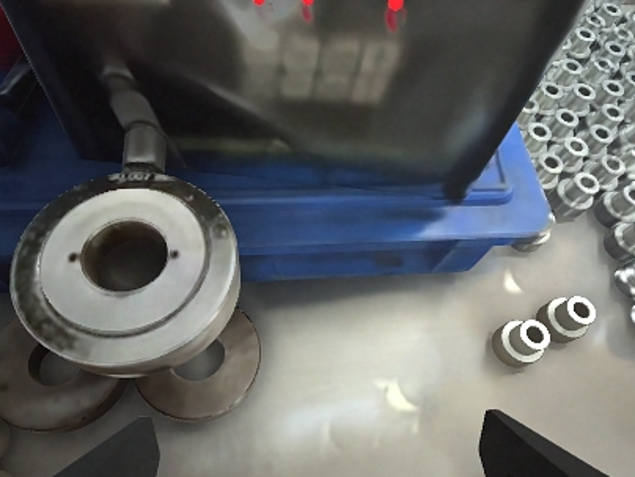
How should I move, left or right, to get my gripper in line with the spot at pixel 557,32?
right
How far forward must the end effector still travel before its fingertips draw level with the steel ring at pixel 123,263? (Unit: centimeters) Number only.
9.1
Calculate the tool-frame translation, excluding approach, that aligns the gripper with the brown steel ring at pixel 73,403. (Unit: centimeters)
13.0 left, then 7.8 down
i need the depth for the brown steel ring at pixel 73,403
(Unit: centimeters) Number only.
23.1
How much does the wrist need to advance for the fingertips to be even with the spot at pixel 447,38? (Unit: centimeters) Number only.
9.9
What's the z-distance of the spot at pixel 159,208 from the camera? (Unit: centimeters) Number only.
18.0
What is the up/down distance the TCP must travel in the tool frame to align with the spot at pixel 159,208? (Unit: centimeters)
3.1 up
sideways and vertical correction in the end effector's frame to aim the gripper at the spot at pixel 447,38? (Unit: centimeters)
4.9 right, then 9.3 up
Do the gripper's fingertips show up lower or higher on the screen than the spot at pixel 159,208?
Lower.
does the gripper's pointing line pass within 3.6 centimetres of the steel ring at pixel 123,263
Nope.
